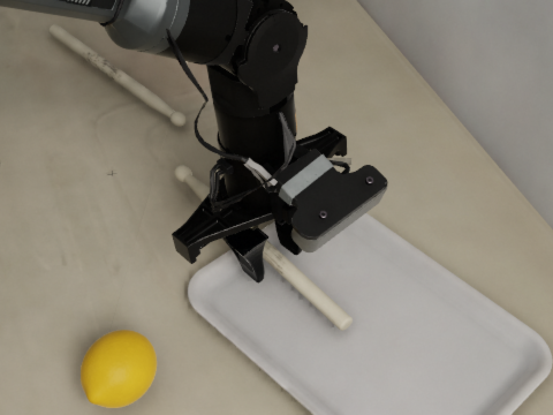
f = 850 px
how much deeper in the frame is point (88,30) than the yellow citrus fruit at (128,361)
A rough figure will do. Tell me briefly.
It's 39 cm deeper.

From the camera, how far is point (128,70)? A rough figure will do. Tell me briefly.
The depth is 94 cm.

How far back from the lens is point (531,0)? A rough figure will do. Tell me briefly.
About 78 cm from the camera.

